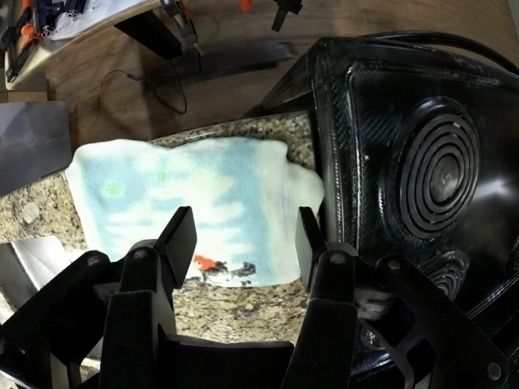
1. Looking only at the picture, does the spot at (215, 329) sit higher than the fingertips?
no
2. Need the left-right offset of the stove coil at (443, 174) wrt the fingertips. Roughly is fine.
right by 8 in
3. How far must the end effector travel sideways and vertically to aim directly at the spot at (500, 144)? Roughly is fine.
right by 15 in, up by 2 in
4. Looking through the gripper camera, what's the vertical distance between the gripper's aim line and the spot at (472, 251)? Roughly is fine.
down by 5 in
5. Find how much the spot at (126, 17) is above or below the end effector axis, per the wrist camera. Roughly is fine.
up by 8 in
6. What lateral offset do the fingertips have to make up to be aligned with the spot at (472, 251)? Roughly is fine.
right by 15 in
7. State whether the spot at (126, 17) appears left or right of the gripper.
left
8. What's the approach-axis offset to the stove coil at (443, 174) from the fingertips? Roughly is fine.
3 in
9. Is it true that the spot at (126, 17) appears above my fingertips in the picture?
yes
